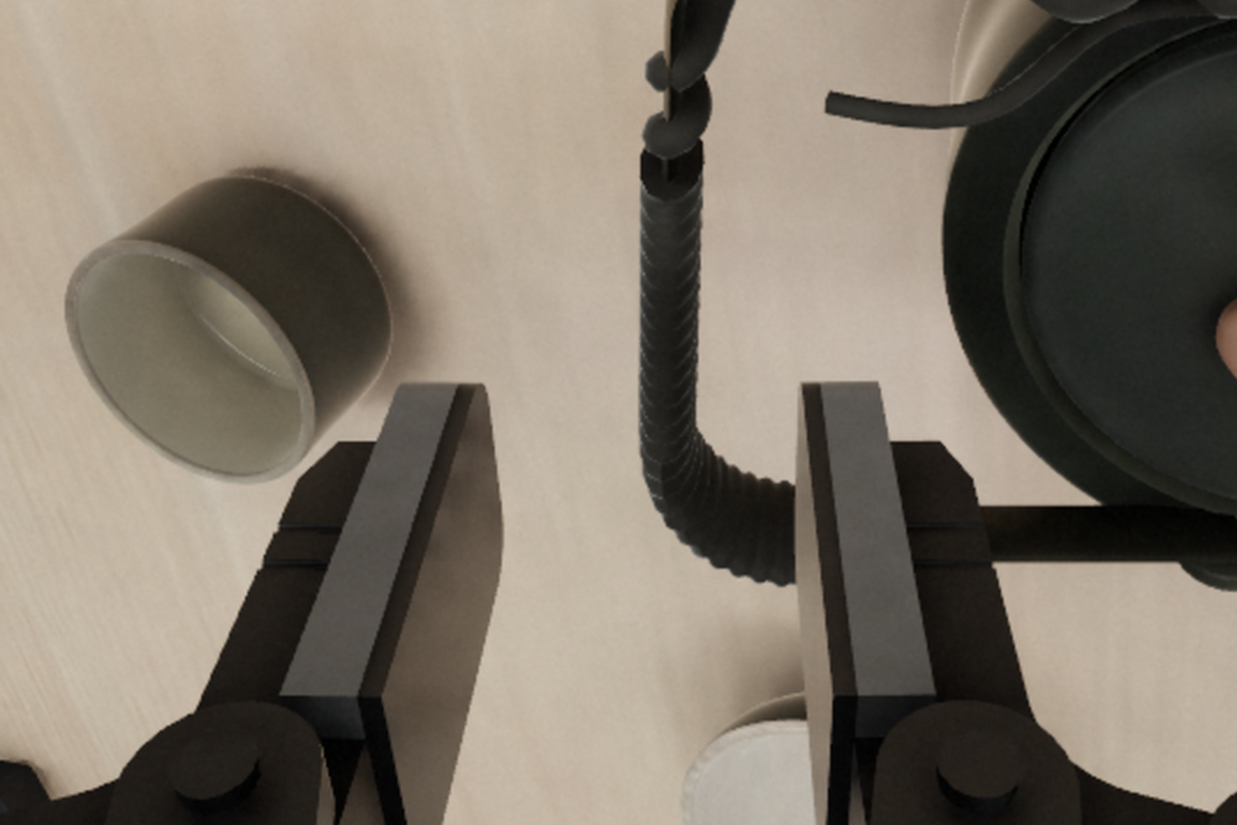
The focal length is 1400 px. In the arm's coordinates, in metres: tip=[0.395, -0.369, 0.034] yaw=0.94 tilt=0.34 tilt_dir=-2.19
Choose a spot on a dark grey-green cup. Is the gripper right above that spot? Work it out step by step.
Dark grey-green cup: at (204, 280)
Where the gripper would land: (951, 13)
Offset right in the image ≈ -0.157 m
Offset up in the image ≈ -0.080 m
Image right, in the arm's axes = (cos(yaw), sin(yaw)) = (cos(0.94), sin(0.94)) = (0.590, 0.808)
Image up, in the arm's axes = (-sin(yaw), cos(yaw)) = (-0.808, 0.590)
Move = offset right × image right + offset up × image up = -0.157 × (0.590, 0.808) + (-0.080) × (-0.808, 0.590) = (-0.028, -0.174) m
New position = tip + move = (0.395, -0.369) + (-0.028, -0.174) = (0.367, -0.543) m
Distance to move = √((-0.028)² + (-0.174)²) = 0.176 m
Lined up (within 0.02 m)? 0.176 ≥ 0.02, so no
